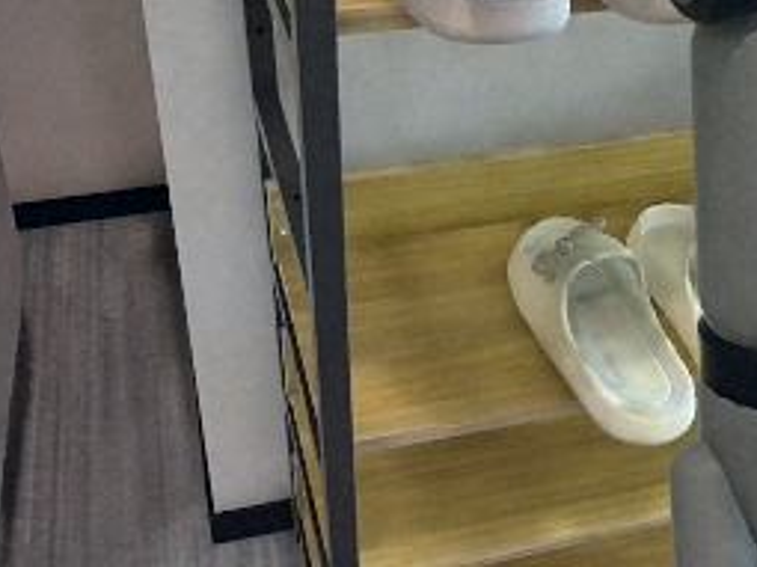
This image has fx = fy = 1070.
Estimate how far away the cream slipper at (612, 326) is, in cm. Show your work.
True span ≈ 9.7 cm
Opposite edges: (549, 359), (652, 307)
Span in pixels = √((652 − 549)² + (359 − 307)²) = 115 px
Distance from the camera = focal length × true span ÷ span in pixels = 1070 × 9.7 ÷ 115 = 90.3 cm
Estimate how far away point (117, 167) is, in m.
1.74
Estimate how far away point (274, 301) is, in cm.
106.6
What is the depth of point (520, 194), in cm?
104.0
